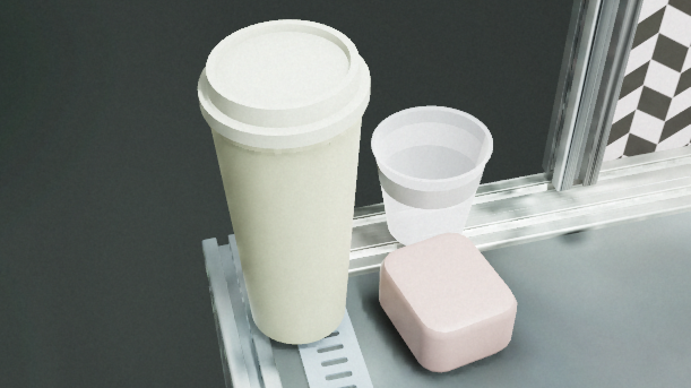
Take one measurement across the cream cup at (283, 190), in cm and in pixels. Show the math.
True size: about 19.2 cm
Edges: (283, 20), (283, 342)
Size in pixels = 342 - 20 = 322 px
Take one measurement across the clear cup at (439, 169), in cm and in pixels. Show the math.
True size: about 6.9 cm
Edges: (380, 182), (488, 160)
Size in pixels = sqrt((488 - 380)^2 + (182 - 160)^2) = 110 px
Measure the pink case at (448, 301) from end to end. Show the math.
True size: about 8.2 cm
Edges: (410, 244), (485, 357)
Size in pixels = sqrt((485 - 410)^2 + (357 - 244)^2) = 136 px
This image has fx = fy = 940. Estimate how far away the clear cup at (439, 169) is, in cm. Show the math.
Depth = focal length * true size / size in pixels = 940 * 6.9 / 110 = 59.0 cm
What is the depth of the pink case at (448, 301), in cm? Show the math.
Depth = focal length * true size / size in pixels = 940 * 8.2 / 136 = 56.7 cm
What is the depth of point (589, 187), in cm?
66.4
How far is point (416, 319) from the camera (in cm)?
54.5
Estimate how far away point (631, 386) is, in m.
0.557
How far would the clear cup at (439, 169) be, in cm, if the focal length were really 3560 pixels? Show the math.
Depth = focal length * true size / size in pixels = 3560 * 6.9 / 110 = 223.3 cm
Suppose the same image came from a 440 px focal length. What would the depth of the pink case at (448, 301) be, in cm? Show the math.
Depth = focal length * true size / size in pixels = 440 * 8.2 / 136 = 26.5 cm
